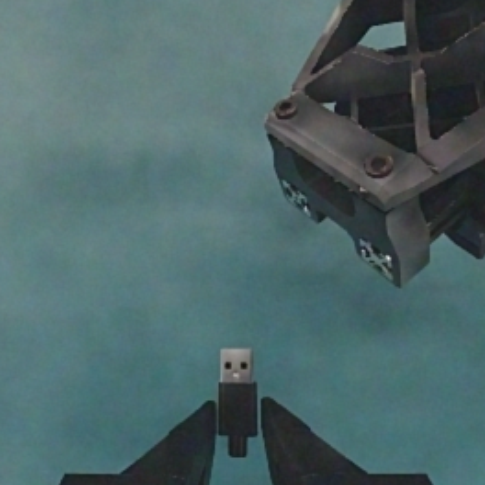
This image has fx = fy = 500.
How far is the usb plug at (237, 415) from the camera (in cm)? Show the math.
Real span ≈ 3.7 cm
Endpoints: (237, 349), (237, 457)
Apparent span = 457 - 349 = 108 px
Depth = focal length * real span / apparent span = 500 * 3.7 / 108 = 17.1 cm
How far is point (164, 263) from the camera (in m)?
0.259
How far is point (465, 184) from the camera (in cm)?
12.2
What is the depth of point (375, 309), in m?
0.253
